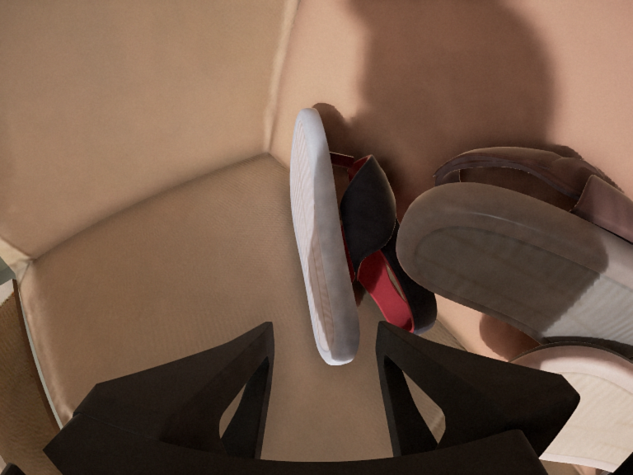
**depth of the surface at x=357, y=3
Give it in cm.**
11.0

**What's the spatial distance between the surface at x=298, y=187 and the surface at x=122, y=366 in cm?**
13.2

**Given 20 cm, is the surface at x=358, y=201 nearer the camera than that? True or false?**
true

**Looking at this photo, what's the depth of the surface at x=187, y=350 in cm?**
11.9

